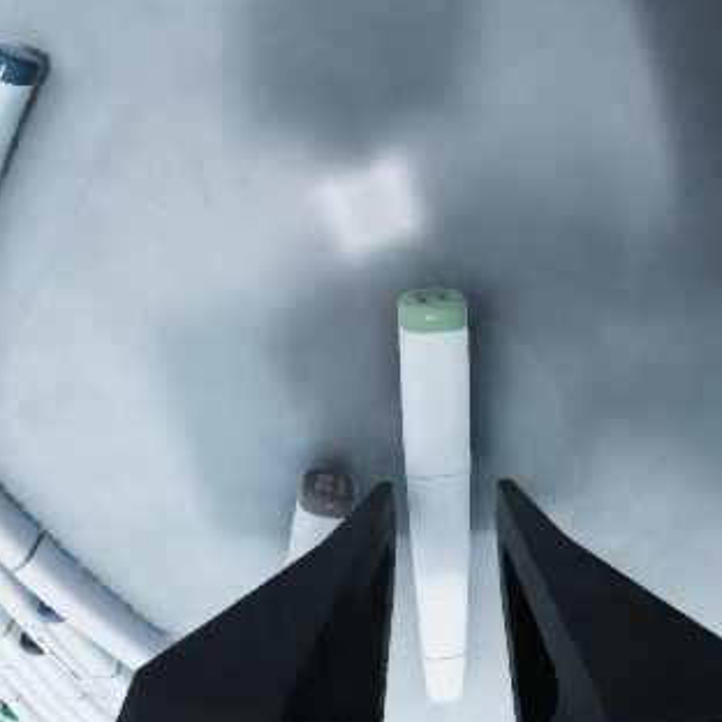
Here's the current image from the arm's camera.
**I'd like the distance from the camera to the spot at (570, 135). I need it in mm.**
around 88 mm

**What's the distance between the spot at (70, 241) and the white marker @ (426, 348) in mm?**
around 81 mm

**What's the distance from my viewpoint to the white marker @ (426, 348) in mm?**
around 93 mm

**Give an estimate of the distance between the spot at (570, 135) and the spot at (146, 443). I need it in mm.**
around 120 mm

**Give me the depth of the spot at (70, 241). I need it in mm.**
around 98 mm

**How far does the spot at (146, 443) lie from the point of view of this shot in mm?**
around 120 mm

